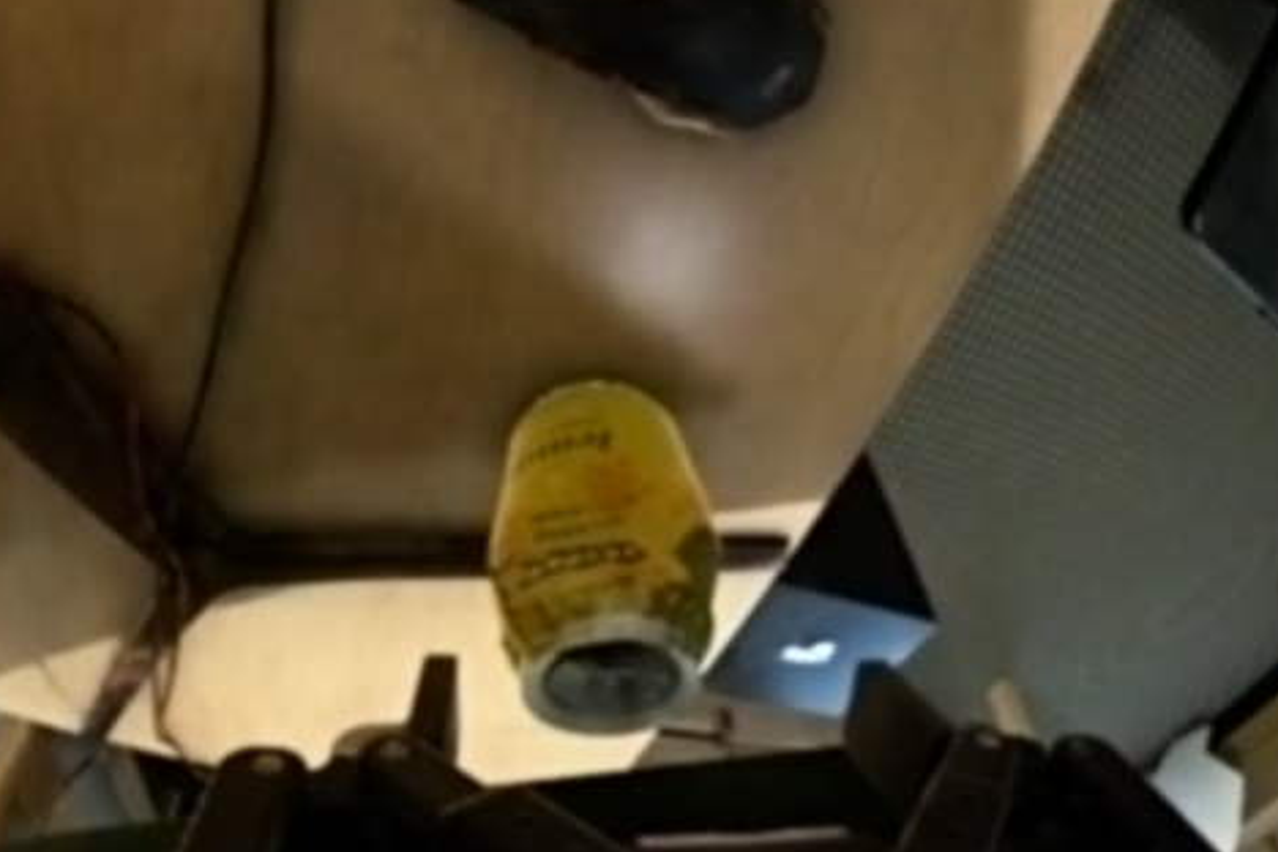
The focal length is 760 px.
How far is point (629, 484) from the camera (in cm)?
24.3
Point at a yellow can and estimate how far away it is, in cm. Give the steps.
Position in the image: (613, 476)
Edge pixels: (604, 382), (604, 737)
Apparent size = 737 - 382 = 355 px
Real size: about 12.5 cm
Distance = focal length * real size / apparent size = 760 * 12.5 / 355 = 26.8 cm
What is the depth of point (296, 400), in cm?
29.5
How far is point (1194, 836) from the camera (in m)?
0.077
